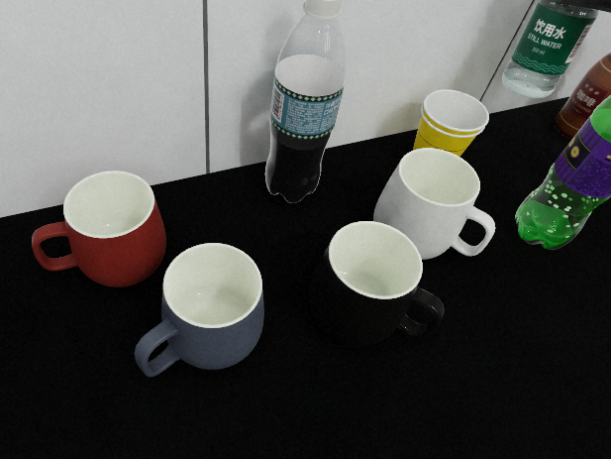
- What's the grasp width for the cola bottle at [289, 167]?
(A) 6.6 cm
(B) 1.9 cm
(C) 3.5 cm
(D) 12.3 cm
- A
- what's the real distance the blue-gray cup at [204, 298] to the red mug at [128, 222]
(A) 12.7 cm
(B) 20.0 cm
- A
- Edge to edge, how wide is the black mug at [375, 259]?
(A) 10.4 cm
(B) 18.5 cm
- A
